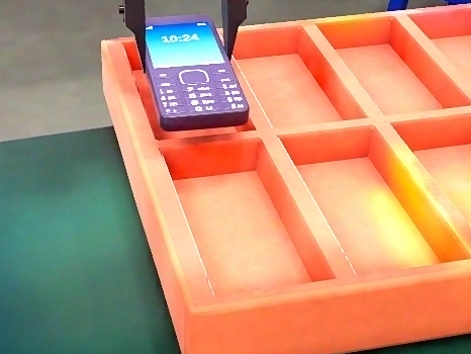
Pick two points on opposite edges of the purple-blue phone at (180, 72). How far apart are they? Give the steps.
Actual size ≈ 5.6 cm
Endpoints: (146, 76), (233, 68)
Apparent size = sqrt((233 - 146)^2 + (76 - 68)^2) = 87 px
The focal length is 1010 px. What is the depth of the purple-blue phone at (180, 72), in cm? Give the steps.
Distance from the camera = focal length * actual size / apparent size = 1010 * 5.6 / 87 = 65.0 cm
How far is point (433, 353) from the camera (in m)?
0.530
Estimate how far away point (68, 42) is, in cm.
247.8
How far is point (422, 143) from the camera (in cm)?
66.1
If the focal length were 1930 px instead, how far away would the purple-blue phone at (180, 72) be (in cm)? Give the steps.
Distance from the camera = focal length * actual size / apparent size = 1930 * 5.6 / 87 = 124.2 cm
